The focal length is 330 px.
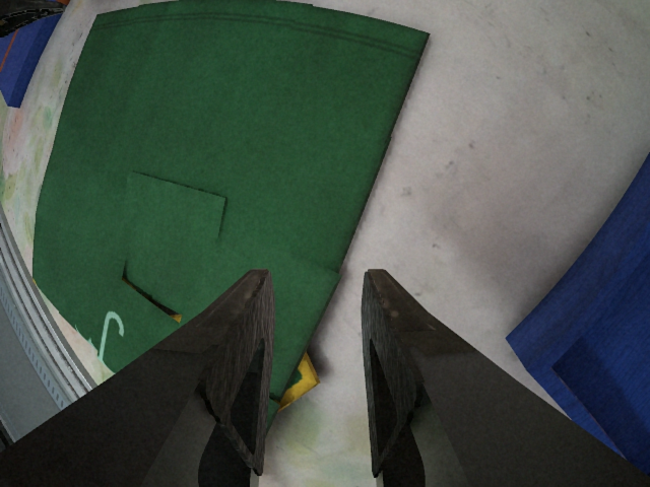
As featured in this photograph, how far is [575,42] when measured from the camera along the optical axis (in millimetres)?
121

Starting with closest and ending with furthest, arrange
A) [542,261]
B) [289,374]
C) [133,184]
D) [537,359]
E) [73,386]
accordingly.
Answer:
1. [537,359]
2. [542,261]
3. [289,374]
4. [133,184]
5. [73,386]

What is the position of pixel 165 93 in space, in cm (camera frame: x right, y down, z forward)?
(-10.7, -10.0, 18.5)

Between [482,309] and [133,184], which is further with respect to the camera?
[133,184]

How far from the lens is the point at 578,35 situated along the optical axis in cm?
12.0

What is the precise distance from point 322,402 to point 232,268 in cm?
9.6

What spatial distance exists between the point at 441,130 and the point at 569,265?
98mm

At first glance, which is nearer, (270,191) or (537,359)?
(537,359)

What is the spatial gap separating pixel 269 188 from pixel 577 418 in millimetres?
196

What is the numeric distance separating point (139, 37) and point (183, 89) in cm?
8.1

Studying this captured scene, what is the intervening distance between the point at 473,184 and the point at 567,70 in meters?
0.090

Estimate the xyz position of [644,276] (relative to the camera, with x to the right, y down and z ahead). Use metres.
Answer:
(0.178, 0.018, 0.119)

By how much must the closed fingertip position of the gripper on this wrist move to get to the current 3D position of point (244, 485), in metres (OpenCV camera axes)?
(-0.017, 0.044, -0.032)

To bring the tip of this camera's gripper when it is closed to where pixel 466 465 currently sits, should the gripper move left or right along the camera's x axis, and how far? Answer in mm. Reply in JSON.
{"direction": "right", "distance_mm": 16}

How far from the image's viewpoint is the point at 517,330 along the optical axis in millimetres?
143

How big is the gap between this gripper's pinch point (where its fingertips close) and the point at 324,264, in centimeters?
7.5

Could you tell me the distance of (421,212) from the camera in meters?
0.156

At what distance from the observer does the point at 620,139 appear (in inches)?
4.77

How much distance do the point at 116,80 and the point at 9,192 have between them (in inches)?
10.08

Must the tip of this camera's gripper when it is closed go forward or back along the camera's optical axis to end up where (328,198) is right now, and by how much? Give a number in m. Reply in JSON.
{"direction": "forward", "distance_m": 0.072}

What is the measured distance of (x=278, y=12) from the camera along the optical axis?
16.0cm

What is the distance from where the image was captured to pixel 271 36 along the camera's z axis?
0.163 meters

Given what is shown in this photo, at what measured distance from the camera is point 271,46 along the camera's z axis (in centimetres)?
16.3

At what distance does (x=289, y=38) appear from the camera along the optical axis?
0.160 m

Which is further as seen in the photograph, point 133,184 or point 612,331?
point 133,184

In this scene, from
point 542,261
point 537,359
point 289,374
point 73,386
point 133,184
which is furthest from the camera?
point 73,386

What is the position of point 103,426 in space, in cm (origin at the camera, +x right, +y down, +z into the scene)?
(-2.6, 2.2, 2.8)
